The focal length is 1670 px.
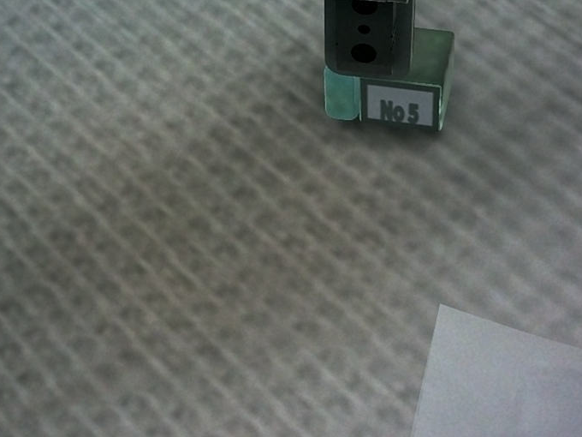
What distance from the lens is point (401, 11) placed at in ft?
1.355

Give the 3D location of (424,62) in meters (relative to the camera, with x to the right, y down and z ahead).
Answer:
(0.037, -0.044, 0.470)

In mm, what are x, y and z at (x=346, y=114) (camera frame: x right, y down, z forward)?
(16, -30, 479)

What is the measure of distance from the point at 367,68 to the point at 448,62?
57mm

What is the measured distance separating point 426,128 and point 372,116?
0.016m

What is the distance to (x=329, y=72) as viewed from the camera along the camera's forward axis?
470mm

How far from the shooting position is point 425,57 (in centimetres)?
47.1

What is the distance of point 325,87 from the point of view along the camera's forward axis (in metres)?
0.474

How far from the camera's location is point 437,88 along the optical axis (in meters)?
0.465

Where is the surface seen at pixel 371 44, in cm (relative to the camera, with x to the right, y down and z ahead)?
(2.0, -4.3, 41.4)

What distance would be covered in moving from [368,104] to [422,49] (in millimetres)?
22

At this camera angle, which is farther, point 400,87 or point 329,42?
point 400,87

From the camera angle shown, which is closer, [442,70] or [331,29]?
[331,29]

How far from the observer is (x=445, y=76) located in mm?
468

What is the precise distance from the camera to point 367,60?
0.419 metres

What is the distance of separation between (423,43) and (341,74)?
0.051m

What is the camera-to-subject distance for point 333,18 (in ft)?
1.373

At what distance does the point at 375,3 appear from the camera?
0.406m

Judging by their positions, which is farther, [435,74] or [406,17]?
[435,74]

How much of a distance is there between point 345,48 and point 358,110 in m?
0.065

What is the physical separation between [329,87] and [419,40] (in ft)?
0.096
